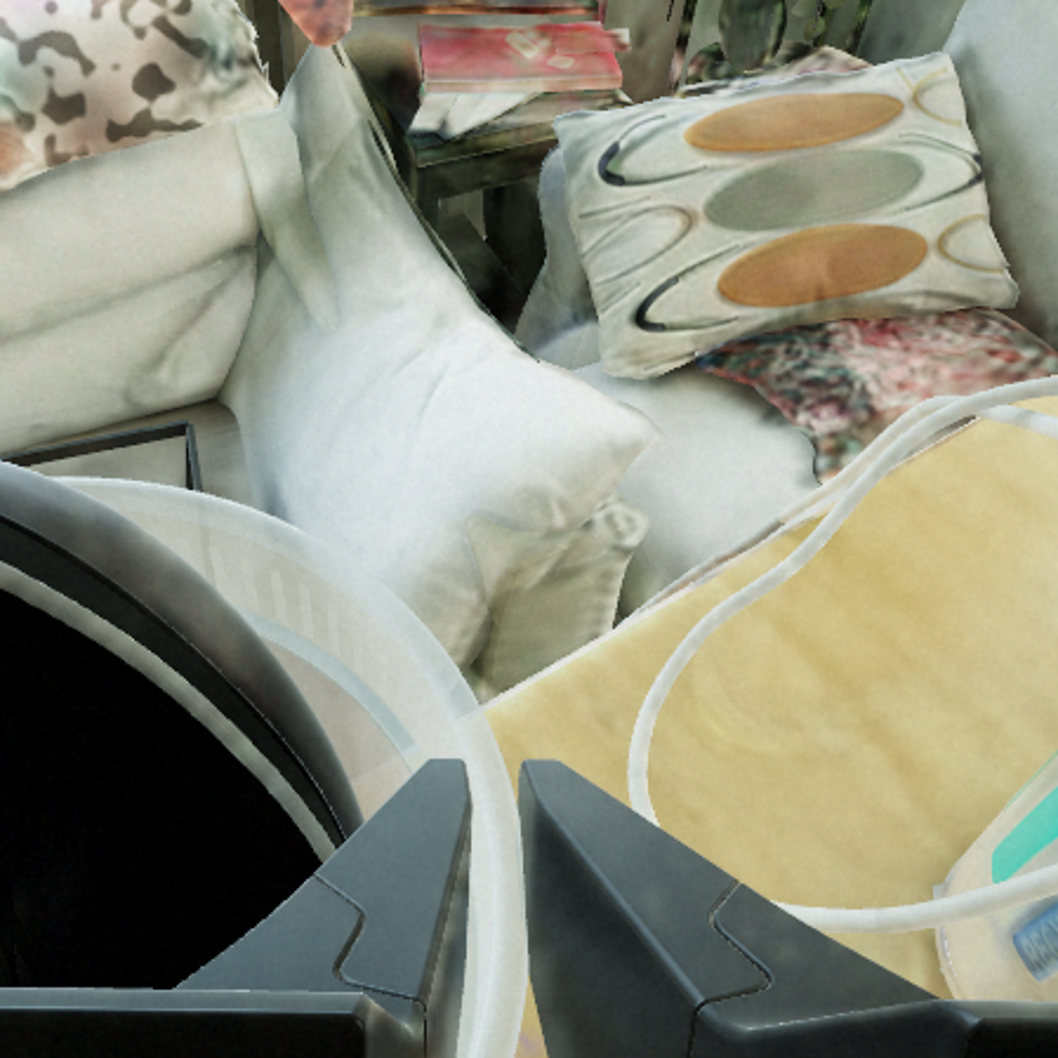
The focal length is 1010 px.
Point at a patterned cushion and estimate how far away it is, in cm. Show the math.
Location: (745, 220)
Opposite edges: (577, 251), (984, 172)
Span in pixels = √((984 − 577)² + (251 − 172)²) = 415 px
Actual span ≈ 45.7 cm
Distance from the camera = focal length × actual span / span in pixels = 1010 × 45.7 / 415 = 111.2 cm
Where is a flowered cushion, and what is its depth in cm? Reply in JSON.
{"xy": [43, 64], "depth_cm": 101.7}
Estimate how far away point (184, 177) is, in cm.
116.1
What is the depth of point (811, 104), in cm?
109.5
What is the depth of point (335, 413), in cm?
102.3
